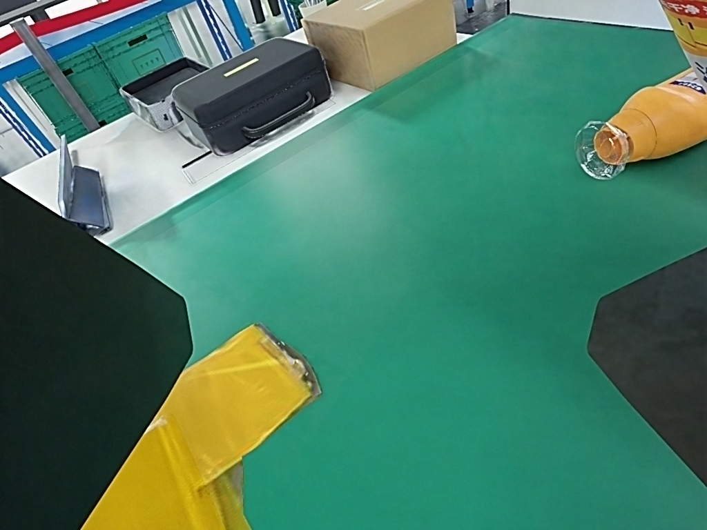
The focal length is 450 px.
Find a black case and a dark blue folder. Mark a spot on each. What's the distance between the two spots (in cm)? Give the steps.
Black case: pixel (274, 83), depth: about 78.9 cm
Dark blue folder: pixel (88, 207), depth: about 75.4 cm
Gap in the image plane: about 37.9 cm
Depth gap = 78.9 - 75.4 = 3.5 cm
Straight-line distance = sqrt(gap in the image plane^2 + depth gap^2) = sqrt(37.9^2 + 3.5^2) = 38.1 cm
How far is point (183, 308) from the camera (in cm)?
8.0
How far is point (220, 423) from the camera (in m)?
0.409
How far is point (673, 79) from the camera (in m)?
0.501
